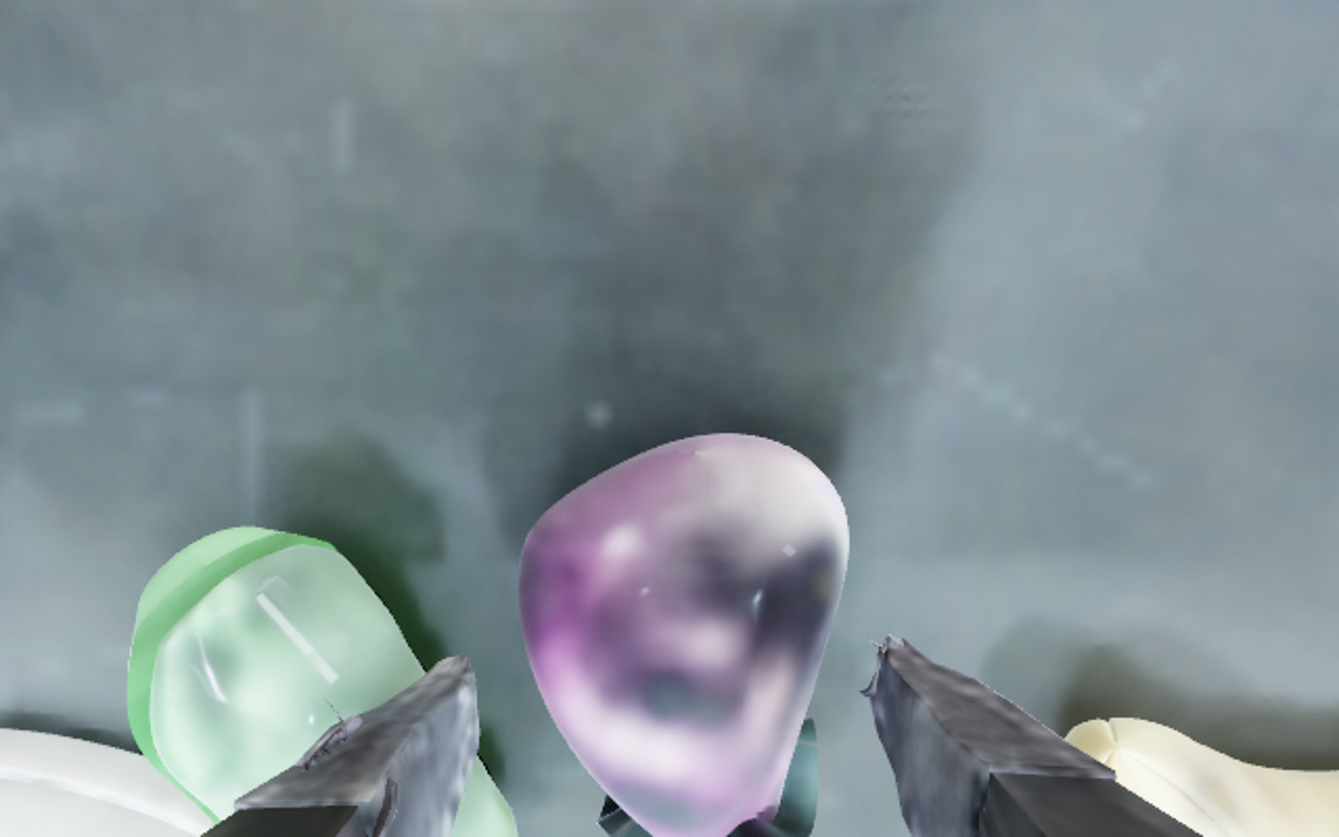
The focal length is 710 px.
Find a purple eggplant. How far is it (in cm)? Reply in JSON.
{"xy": [674, 630], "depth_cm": 7.7}
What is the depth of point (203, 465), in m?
0.107
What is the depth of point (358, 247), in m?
0.091
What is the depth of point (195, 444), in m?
0.105
